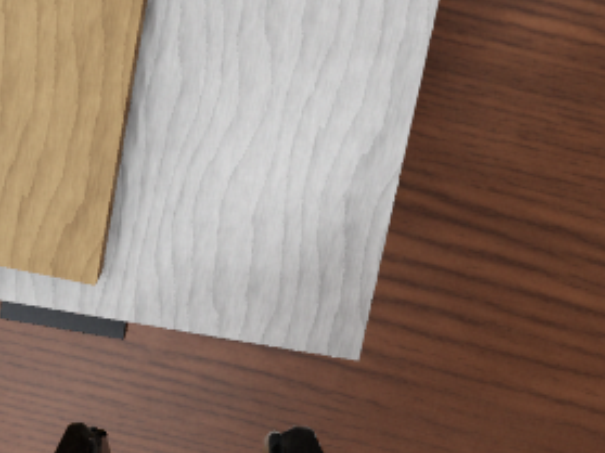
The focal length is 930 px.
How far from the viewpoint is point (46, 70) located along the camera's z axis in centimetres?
19.5

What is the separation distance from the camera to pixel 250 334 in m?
0.224

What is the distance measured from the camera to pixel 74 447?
0.360 feet

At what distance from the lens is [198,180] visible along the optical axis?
0.212 m

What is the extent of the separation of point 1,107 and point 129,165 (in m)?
0.031

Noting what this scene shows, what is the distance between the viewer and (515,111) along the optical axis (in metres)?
0.331

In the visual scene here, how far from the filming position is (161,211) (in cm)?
21.4

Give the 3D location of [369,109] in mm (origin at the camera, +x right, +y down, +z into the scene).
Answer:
(14, -26, 208)

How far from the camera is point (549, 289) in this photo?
352 mm

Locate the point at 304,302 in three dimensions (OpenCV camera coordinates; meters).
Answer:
(0.000, 0.018, 0.221)

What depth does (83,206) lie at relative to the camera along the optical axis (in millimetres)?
204

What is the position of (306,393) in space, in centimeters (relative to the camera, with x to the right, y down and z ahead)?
(0.1, 6.4, 36.3)

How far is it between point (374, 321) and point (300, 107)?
6.38 inches

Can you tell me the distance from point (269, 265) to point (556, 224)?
160mm

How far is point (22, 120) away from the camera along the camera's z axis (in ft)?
0.650
